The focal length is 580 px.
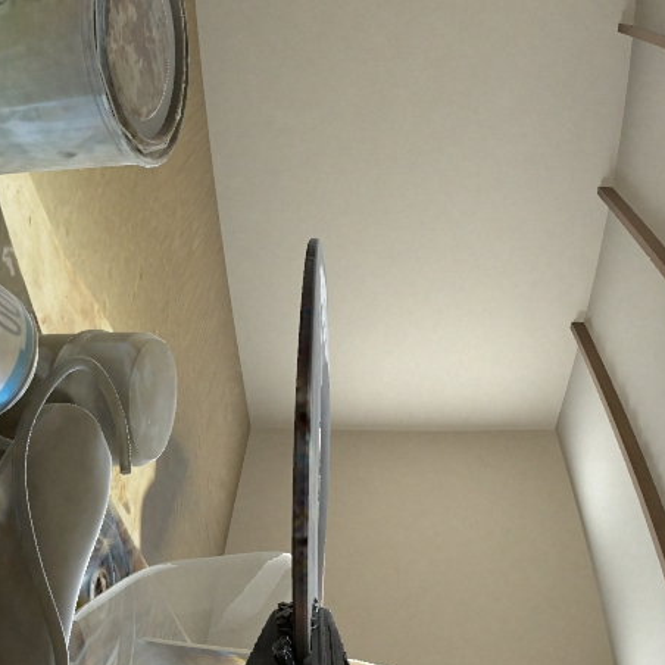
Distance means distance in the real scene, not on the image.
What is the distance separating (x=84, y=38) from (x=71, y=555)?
0.644 ft

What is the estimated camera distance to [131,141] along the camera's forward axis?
20.4 cm

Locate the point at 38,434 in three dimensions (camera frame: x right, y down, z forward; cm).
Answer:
(-12.7, 4.5, 22.6)

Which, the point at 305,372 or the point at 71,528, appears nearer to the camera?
the point at 305,372

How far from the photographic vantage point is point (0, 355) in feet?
0.695

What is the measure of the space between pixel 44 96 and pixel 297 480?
172 millimetres

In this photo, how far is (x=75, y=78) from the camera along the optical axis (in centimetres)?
16.9

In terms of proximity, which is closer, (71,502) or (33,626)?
(33,626)

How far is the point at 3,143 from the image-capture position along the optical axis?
0.192m

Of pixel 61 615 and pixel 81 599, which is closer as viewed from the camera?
pixel 61 615

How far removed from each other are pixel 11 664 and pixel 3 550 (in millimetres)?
44

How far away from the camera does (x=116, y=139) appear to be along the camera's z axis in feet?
0.623

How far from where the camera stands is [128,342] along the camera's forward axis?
0.953 ft

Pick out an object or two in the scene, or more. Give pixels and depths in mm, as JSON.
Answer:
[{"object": "cutting disc", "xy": [306, 484], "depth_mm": 75}]

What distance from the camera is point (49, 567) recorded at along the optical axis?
0.633ft

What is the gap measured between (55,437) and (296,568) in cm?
19.2

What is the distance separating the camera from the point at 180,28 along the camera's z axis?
24.5 centimetres

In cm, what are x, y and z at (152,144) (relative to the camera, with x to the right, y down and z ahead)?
(-7.3, -7.6, 21.9)
